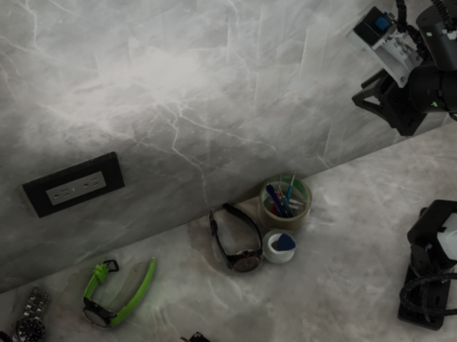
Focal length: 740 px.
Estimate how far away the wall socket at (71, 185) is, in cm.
89.4
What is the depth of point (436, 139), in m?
1.329
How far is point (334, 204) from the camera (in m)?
1.238
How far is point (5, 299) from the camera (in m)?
1.095
